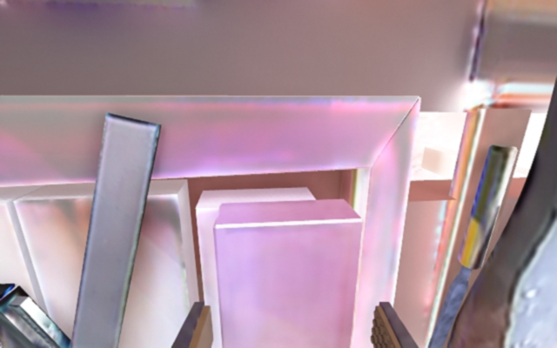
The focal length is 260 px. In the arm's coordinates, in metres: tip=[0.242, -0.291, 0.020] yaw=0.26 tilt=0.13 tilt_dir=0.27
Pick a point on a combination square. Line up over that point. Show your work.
Combination square: at (132, 163)
Spot straight below the gripper: (283, 271)
Error right in the image ≈ -0.073 m
Error up in the image ≈ 0.069 m
Image right, in the arm's axes = (cos(yaw), sin(yaw)) = (cos(0.26), sin(0.26)) = (0.966, 0.257)
Image up, in the arm's axes = (-sin(yaw), cos(yaw)) = (-0.257, 0.966)
Move = error right · image right + error up · image up = -0.073 · (0.966, 0.257) + 0.069 · (-0.257, 0.966) = (-0.088, 0.048) m
Goal = tip + move = (0.242, -0.291) + (-0.088, 0.048) = (0.154, -0.243) m
Distance to move = √((-0.088)² + 0.048²) = 0.100 m
Lined up to begin with (within 0.02 m)? 0.100 ≥ 0.02, so no
